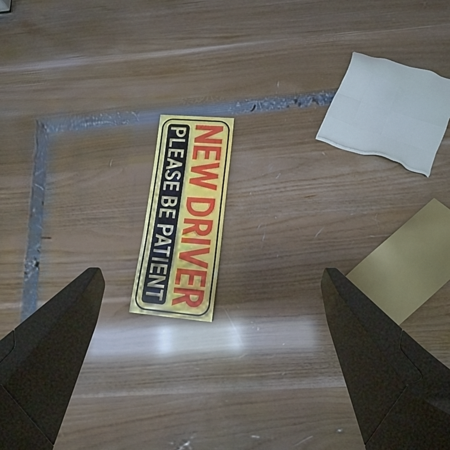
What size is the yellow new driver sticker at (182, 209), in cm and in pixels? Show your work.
Real span ≈ 26.5 cm
Edges: (170, 317), (194, 116)
Span in the image = √((194 − 170)² + (317 − 116)²) = 202 px
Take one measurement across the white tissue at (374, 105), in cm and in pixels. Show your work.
Real span ≈ 14.6 cm
Edges: (336, 93), (445, 129)
Span in the image = √((445 − 336)² + (129 − 93)²) = 115 px
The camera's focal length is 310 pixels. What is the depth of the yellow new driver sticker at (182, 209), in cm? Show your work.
Depth = focal length × real span / span in the image = 310 × 26.5 / 202 = 40.7 cm
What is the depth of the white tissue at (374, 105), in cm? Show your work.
Depth = focal length × real span / span in the image = 310 × 14.6 / 115 = 39.4 cm
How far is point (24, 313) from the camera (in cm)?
39.1
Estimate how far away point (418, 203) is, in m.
0.389
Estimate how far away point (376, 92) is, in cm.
41.6
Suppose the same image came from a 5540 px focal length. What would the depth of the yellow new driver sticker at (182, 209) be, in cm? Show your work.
Depth = focal length × real span / span in the image = 5540 × 26.5 / 202 = 726.8 cm
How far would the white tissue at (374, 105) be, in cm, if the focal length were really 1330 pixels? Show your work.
Depth = focal length × real span / span in the image = 1330 × 14.6 / 115 = 168.9 cm
